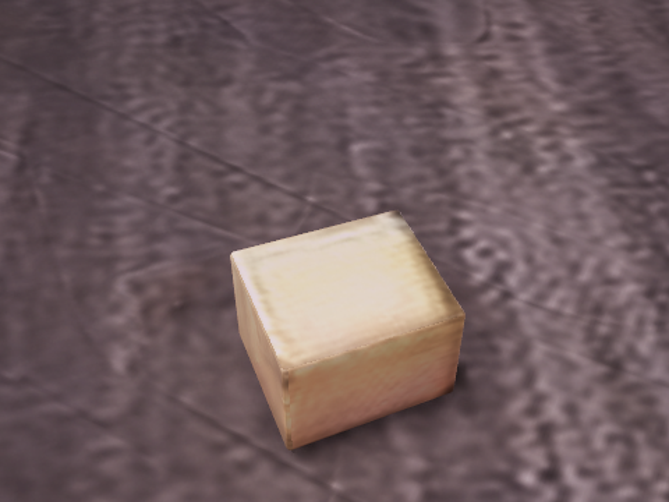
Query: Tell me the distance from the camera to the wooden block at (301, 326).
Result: 28.6 cm
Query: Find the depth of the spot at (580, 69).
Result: 44.5 cm
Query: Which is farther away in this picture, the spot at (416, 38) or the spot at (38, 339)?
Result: the spot at (416, 38)
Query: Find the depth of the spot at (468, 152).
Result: 40.5 cm
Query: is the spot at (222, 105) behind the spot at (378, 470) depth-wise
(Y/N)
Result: Y
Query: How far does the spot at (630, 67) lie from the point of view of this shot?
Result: 44.7 cm
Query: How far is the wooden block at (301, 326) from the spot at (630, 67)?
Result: 24.1 cm
